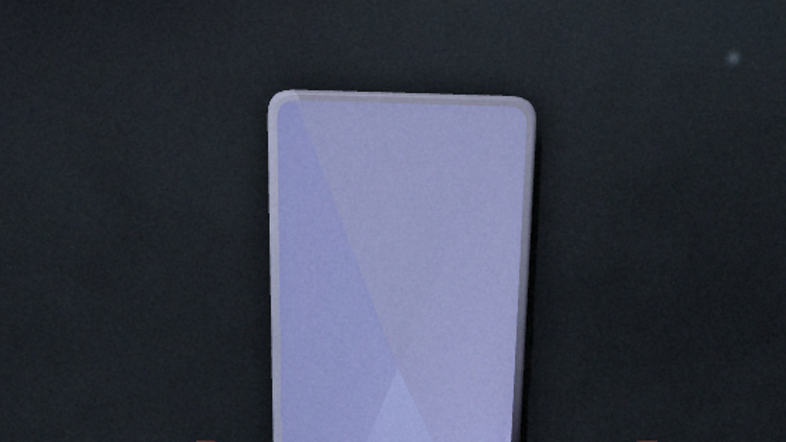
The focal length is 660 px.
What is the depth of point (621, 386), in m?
0.199
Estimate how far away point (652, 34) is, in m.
0.182
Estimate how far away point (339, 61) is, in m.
0.183
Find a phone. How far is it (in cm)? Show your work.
Pixel: (354, 257)
Edges: (270, 318), (526, 318)
Size in pixels = 526 - 270 = 256 px
Physical size ≈ 7.2 cm
Depth = focal length · physical size / size in pixels = 660 · 7.2 / 256 = 18.6 cm
